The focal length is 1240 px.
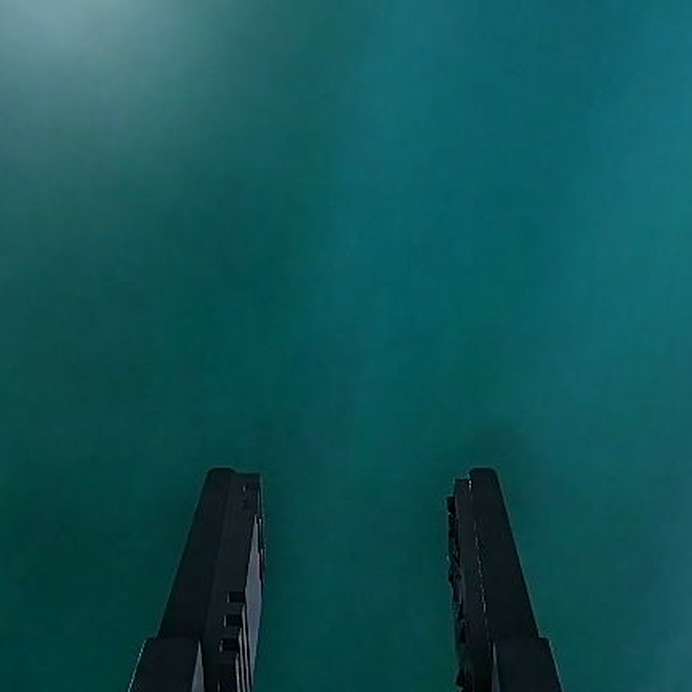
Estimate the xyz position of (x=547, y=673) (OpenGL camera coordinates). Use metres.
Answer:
(0.021, -0.034, -0.129)

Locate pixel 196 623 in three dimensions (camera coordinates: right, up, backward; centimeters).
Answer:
(-1.7, -3.2, -14.4)

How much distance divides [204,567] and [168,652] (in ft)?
0.07

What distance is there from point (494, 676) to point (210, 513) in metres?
0.05

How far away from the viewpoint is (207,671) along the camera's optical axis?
0.452 feet

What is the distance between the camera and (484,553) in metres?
0.15

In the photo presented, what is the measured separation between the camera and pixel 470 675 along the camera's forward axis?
14.0 cm

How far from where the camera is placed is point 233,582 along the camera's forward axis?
0.491ft

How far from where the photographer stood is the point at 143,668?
13.1 cm

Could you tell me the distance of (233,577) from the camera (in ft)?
0.49

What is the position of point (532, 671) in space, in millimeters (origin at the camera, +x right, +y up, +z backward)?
(20, -34, -130)

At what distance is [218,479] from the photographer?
0.17 metres

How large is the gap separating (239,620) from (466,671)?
1.06 inches

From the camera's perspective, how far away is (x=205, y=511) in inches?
6.38

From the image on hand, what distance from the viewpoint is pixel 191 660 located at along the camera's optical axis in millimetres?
132
